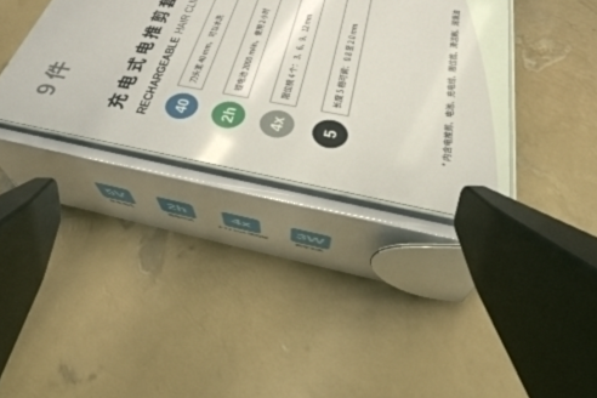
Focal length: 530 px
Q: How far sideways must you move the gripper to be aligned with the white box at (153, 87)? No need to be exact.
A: Left 4 cm.
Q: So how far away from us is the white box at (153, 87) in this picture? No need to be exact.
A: 22 cm.
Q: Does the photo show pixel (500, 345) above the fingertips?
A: No.
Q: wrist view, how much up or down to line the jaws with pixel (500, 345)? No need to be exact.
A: Down 11 cm.
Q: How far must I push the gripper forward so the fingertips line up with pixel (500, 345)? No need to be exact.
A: 6 cm.
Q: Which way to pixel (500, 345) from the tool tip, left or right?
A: Right.
